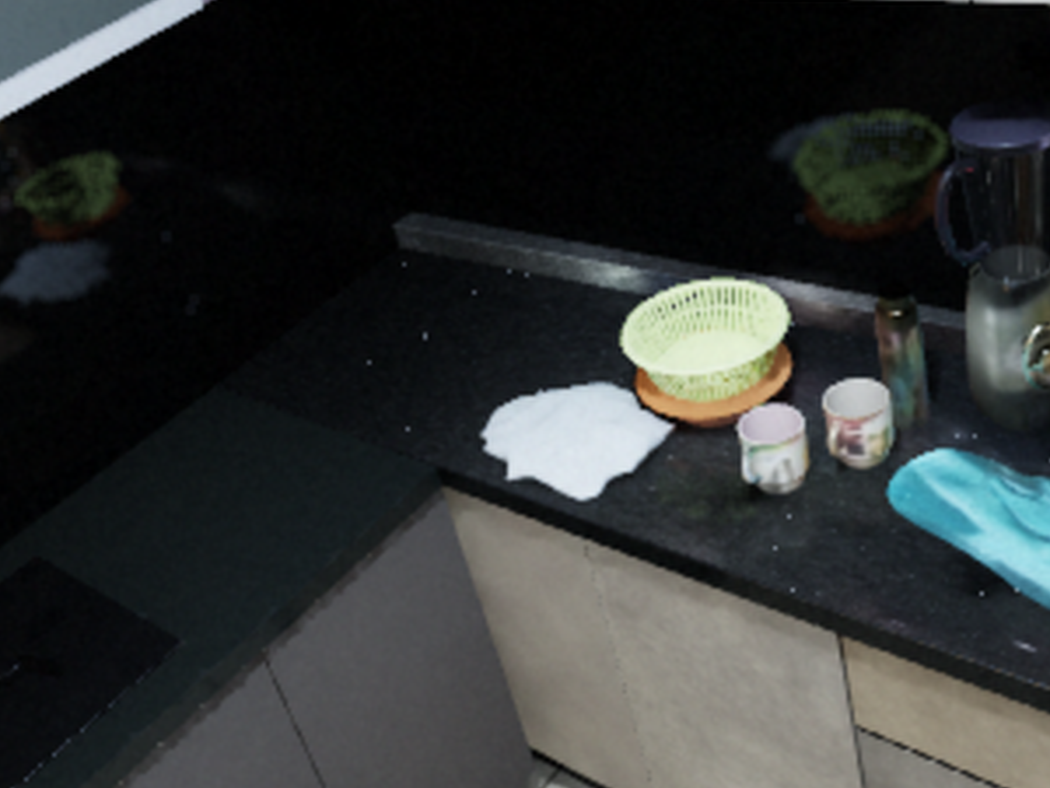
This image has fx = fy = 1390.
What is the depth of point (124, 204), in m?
2.42
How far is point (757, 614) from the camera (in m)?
1.92
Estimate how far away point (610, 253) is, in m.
2.57
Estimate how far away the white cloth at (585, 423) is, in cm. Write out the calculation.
Real size ≈ 24.0 cm
Opposite edges: (511, 479), (627, 392)
Size in the image = √((627 − 511)² + (479 − 392)²) = 145 px
Depth = focal length × real size / size in the image = 1390 × 24.0 / 145 = 230.1 cm
